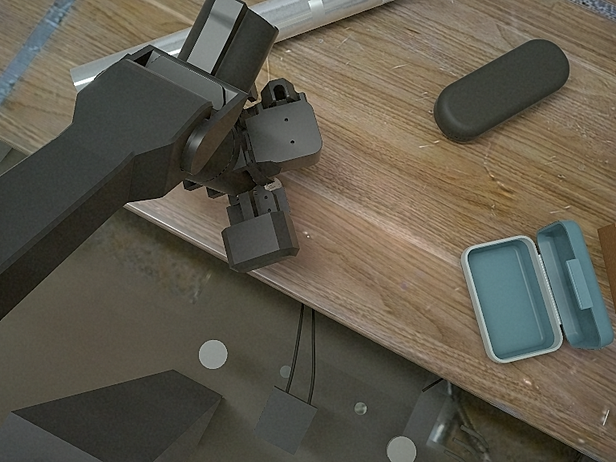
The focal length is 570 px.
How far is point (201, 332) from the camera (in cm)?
143.1
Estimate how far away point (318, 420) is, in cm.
140.4
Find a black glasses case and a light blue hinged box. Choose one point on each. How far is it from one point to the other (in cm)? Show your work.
Black glasses case: pixel (532, 79), depth ~ 61.6 cm
Light blue hinged box: pixel (516, 291), depth ~ 60.3 cm
Gap in the image plane ~ 22.8 cm
Depth gap = 61.6 - 60.3 = 1.3 cm
Distance = sqrt(gap in the image plane**2 + depth gap**2) = sqrt(22.8**2 + 1.3**2) = 22.8 cm
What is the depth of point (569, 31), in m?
0.667
